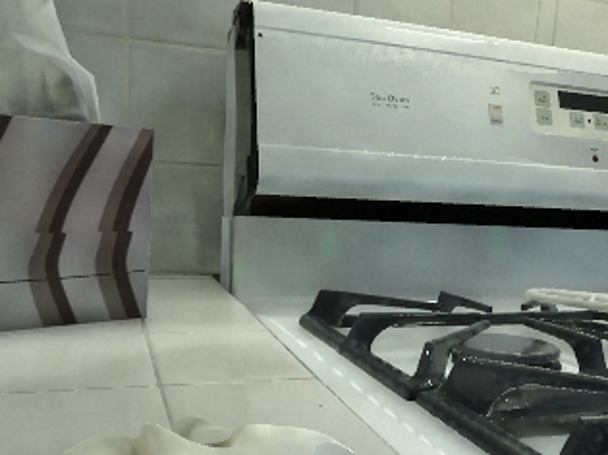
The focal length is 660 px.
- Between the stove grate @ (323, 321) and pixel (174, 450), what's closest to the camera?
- Pixel (174, 450).
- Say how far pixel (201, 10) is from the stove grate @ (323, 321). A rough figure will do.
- 33 cm.
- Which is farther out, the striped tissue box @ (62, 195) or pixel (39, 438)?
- The striped tissue box @ (62, 195).
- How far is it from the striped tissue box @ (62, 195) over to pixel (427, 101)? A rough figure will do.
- 34 cm.
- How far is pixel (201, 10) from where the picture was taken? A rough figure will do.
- 67 cm.
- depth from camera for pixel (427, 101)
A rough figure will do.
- 61 cm.
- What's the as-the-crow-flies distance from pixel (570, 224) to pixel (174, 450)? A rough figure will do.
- 63 cm.
